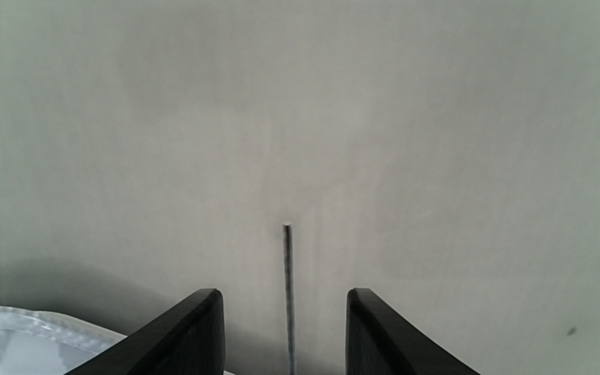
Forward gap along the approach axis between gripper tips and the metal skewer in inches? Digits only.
0.4

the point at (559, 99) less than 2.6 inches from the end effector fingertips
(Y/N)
N

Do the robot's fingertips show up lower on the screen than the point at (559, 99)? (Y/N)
Y

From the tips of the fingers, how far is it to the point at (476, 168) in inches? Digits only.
3.2

